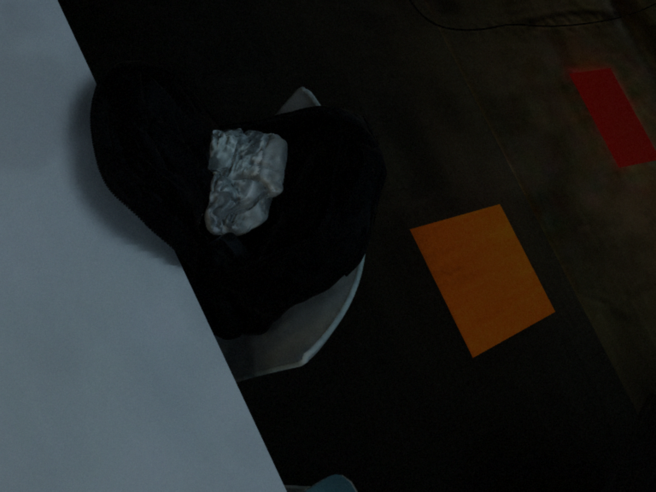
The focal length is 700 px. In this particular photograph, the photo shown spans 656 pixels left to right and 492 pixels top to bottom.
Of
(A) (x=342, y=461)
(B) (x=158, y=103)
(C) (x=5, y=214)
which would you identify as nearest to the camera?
(C) (x=5, y=214)

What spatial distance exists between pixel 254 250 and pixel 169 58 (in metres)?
1.142

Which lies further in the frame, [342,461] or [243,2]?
[243,2]

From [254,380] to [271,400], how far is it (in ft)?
0.220

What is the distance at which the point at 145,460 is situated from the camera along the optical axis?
0.761 m

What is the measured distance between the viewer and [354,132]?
93.5cm

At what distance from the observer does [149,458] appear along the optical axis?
76.4 cm

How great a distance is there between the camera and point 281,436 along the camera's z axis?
1739mm

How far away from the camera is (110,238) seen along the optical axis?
0.843 metres

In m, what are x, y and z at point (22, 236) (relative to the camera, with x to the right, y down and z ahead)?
(-0.340, -0.011, 0.776)

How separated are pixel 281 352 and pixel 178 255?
19.8 cm

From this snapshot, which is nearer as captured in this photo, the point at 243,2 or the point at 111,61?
the point at 111,61

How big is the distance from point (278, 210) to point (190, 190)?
0.182 m

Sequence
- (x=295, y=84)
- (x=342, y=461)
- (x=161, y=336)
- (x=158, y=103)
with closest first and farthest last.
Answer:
1. (x=161, y=336)
2. (x=158, y=103)
3. (x=342, y=461)
4. (x=295, y=84)

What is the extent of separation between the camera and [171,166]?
893 millimetres

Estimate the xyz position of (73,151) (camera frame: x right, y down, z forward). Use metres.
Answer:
(-0.314, -0.116, 0.859)

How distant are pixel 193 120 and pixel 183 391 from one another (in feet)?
1.292

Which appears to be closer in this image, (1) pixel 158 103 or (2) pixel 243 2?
(1) pixel 158 103

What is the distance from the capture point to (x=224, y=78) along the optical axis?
2.124 metres

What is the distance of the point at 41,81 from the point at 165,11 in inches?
51.75

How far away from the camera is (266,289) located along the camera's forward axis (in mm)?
919

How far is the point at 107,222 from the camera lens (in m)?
0.849

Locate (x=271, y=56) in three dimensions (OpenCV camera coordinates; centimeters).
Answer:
(-18.8, -62.5, 230.3)
